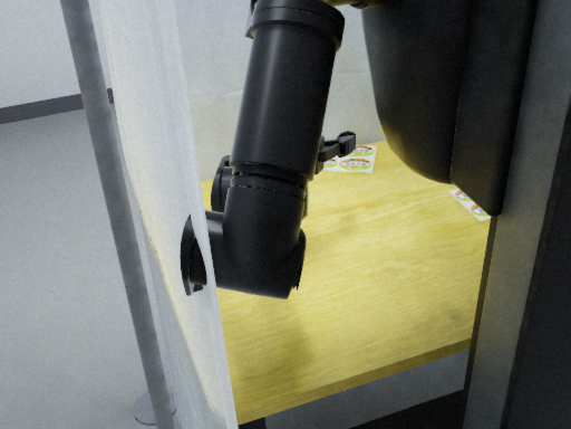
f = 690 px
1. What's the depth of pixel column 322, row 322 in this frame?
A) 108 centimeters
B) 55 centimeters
A) 108 centimeters
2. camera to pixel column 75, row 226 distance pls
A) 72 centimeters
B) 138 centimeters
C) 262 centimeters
C) 262 centimeters
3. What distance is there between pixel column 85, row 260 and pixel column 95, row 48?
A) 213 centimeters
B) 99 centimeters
A) 213 centimeters
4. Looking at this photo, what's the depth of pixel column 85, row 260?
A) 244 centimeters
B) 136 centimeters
A) 244 centimeters
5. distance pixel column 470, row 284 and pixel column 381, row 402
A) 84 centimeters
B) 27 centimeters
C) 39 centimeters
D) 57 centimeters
A) 84 centimeters
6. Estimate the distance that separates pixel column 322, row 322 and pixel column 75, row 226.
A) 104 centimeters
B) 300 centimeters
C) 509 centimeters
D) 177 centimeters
D) 177 centimeters
